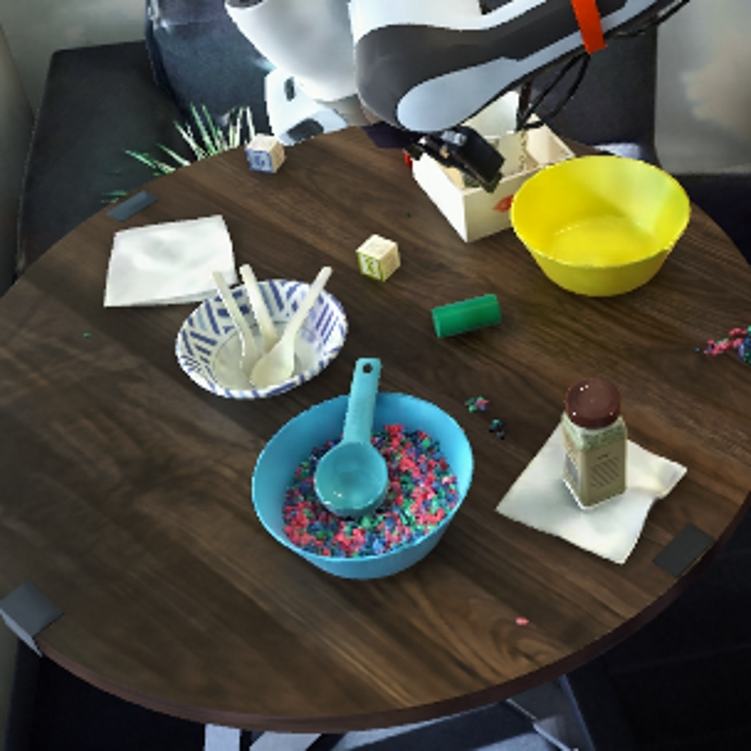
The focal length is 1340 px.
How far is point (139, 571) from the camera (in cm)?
108.6
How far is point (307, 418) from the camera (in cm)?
112.1
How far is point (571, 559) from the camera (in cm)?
108.3
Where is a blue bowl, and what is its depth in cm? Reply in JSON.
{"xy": [324, 428], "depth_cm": 113.2}
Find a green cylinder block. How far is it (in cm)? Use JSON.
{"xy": [470, 317], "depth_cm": 126.7}
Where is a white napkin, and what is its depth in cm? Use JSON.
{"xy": [186, 268], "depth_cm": 135.2}
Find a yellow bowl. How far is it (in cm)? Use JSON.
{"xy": [581, 230], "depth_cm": 138.7}
